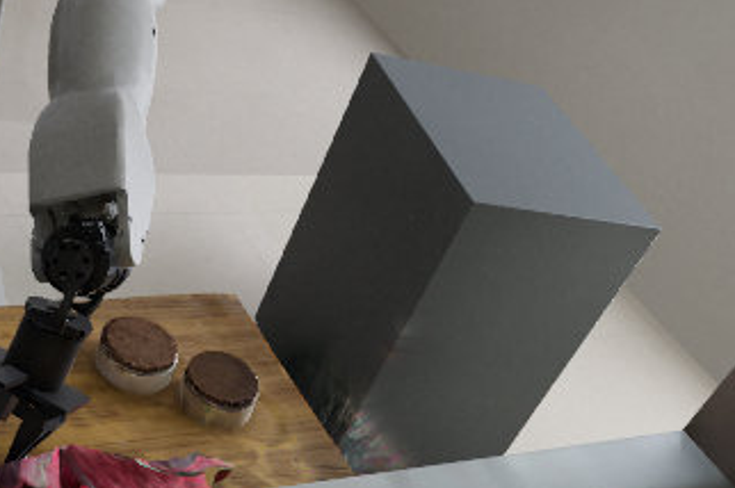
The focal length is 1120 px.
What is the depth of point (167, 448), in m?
1.138
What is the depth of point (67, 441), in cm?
109.8
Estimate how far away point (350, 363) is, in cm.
230.7
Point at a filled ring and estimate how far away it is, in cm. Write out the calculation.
Position in the image: (231, 397)
Edges: (182, 374), (254, 405)
Size in the image = sqrt((254 - 182)^2 + (405 - 374)^2) = 78 px
Real size ≈ 8.4 cm
Distance = focal length * real size / size in the image = 1120 * 8.4 / 78 = 120.6 cm
